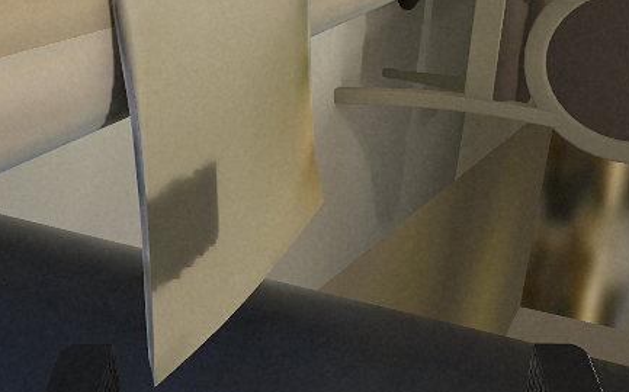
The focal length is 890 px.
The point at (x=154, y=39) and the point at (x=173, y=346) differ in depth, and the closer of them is the point at (x=154, y=39).
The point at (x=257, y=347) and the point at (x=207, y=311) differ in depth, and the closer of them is the point at (x=207, y=311).
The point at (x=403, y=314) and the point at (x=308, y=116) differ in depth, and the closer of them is the point at (x=308, y=116).
